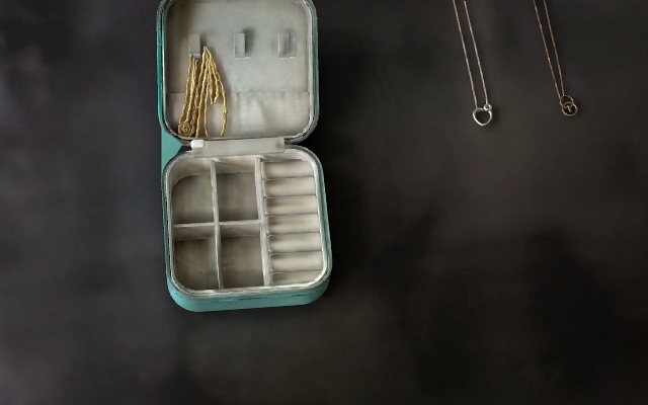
**Question:** Along the viewing direction, how far away is point 225,226 in inches? Roughly is fine. Return JSON.
**Answer:** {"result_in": 32}

**Question:** Between the green jewelry case located at 266,225 and the gold necklace located at 188,128, how far is it in inches? Roughly is fine. Return JSON.
**Answer:** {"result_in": 3}

**Question:** Along the viewing direction, how far away is the green jewelry case located at 266,225 in inches? Roughly is fine. Return JSON.
**Answer:** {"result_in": 32}

**Question:** Measure how far point 255,178 and point 602,84 are from each other. Report lengths in inches. Roughly is fine. Return JSON.
**Answer:** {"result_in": 9}

**Question:** Tell me the distance from the camera to the gold necklace located at 188,128. Report lengths in inches. Roughly is fine. Return JSON.
**Answer:** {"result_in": 33}

**Question:** distance from camera to point 602,84 in inches? Roughly is fine. Return JSON.
**Answer:** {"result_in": 35}

**Question:** So how far away from us is point 232,247 in this picture in inches? Roughly is fine. Return JSON.
**Answer:** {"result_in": 32}

**Question:** Point 486,211 from point 312,182, distance in inches? Roughly is fine. Return JSON.
**Answer:** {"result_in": 4}

